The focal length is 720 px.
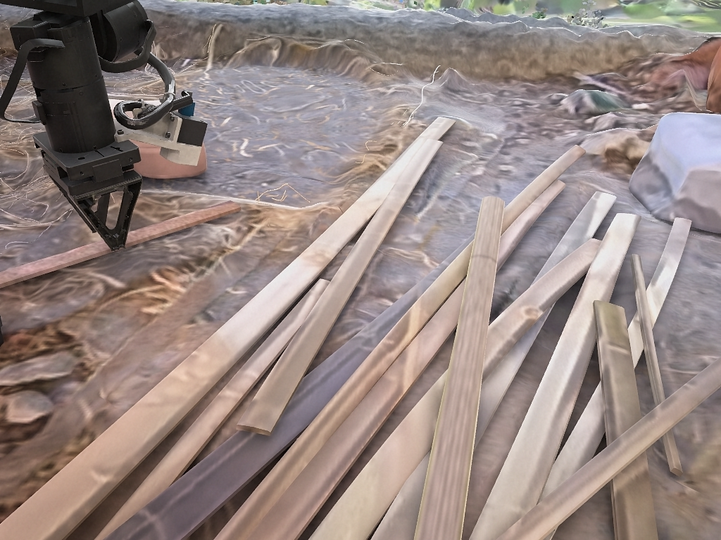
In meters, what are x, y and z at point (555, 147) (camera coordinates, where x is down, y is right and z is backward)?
(-0.190, 0.301, -1.110)

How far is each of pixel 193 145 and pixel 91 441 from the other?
31.7cm

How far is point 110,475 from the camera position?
433mm

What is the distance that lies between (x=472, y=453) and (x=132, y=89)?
0.919m

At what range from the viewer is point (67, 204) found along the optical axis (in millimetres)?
776

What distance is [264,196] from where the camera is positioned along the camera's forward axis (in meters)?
0.856

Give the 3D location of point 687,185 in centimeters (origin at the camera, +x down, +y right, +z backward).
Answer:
(-10.3, 40.1, -88.0)

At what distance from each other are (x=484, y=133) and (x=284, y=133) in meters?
0.317

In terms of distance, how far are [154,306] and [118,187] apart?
11.1 cm

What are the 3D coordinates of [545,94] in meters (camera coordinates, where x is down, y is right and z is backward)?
(-0.323, 0.340, -1.320)

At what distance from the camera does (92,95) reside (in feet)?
1.980

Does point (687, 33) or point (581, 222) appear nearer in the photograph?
point (581, 222)

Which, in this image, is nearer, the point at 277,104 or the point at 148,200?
the point at 148,200

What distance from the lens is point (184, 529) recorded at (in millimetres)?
396

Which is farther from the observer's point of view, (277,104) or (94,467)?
(277,104)

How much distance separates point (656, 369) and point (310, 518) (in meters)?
0.328

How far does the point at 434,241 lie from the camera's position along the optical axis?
791 millimetres

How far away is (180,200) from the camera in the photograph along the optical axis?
798 mm

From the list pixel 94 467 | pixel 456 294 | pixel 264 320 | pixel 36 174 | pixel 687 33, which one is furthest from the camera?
pixel 687 33

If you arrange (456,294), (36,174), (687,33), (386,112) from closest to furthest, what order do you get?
1. (456,294)
2. (36,174)
3. (386,112)
4. (687,33)

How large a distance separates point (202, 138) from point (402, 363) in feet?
1.016

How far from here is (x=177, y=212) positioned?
77.3 centimetres

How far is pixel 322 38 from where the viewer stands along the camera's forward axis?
1.357 m
